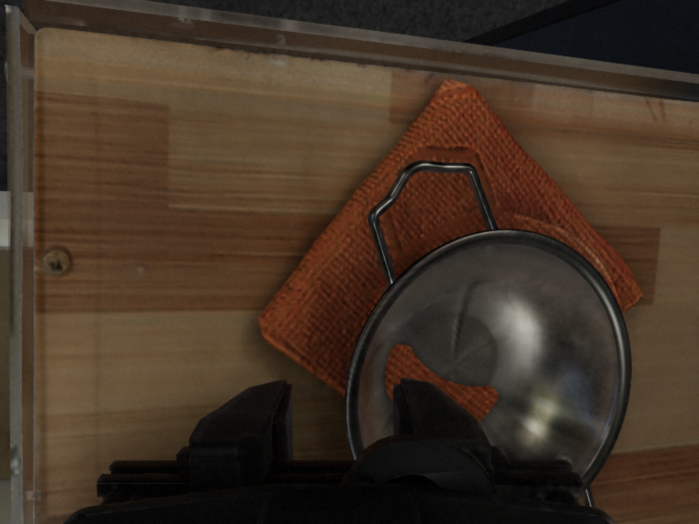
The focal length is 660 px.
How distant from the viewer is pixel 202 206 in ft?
0.647

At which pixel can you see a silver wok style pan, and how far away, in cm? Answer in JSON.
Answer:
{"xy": [553, 313], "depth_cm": 22.1}

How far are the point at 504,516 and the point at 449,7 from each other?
2.752 ft

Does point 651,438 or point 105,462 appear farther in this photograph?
point 651,438

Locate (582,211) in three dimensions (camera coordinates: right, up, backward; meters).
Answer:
(0.086, 0.019, -0.243)

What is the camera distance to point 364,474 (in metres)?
0.127

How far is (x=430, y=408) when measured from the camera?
15.6cm

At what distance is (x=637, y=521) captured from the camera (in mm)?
271

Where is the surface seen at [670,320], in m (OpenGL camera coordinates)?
(0.128, -0.023, -0.264)

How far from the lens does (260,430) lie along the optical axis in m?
0.137

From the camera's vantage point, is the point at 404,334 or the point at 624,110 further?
the point at 624,110

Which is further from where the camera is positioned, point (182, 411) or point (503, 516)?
point (182, 411)

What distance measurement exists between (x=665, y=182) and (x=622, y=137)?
2.8cm

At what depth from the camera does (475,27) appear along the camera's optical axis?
877 millimetres

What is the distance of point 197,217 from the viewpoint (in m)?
0.197

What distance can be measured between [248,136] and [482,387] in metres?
0.115

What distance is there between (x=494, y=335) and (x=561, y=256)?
4.1cm

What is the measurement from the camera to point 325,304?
203 mm
